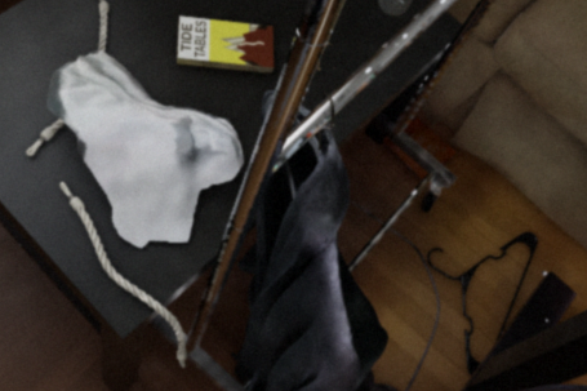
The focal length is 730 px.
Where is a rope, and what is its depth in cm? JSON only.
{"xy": [156, 307], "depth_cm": 105.8}
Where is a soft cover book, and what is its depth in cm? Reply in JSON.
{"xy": [238, 53], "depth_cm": 128.8}
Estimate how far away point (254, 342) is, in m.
1.243
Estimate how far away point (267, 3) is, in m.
1.380
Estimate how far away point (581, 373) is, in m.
1.199
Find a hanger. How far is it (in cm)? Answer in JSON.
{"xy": [463, 278], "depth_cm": 171.2}
